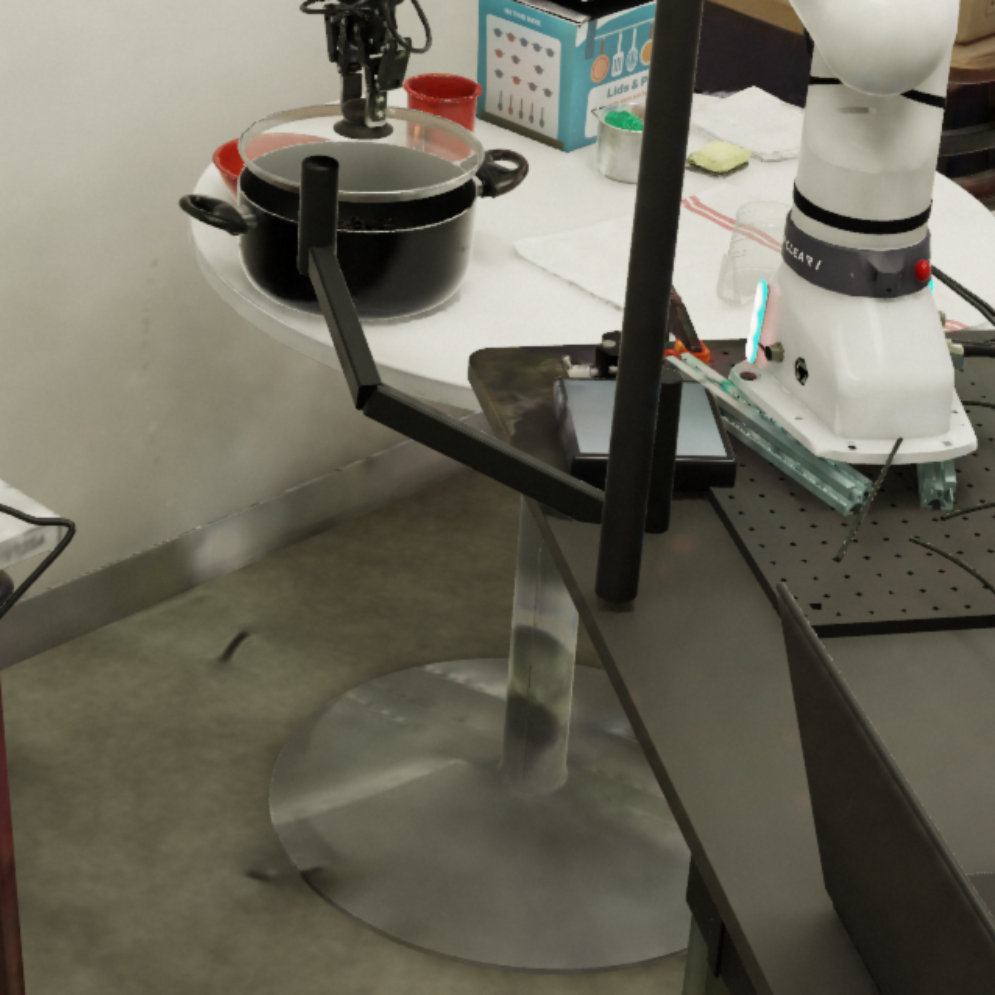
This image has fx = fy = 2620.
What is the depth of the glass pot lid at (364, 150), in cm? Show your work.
True size ≈ 24.7 cm
Edges: (239, 150), (485, 150)
Size in pixels = 485 - 239 = 246 px
Distance = focal length * true size / size in pixels = 2620 * 24.7 / 246 = 263.1 cm
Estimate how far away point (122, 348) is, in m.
3.331
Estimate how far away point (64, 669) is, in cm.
333.7
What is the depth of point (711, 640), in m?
1.899
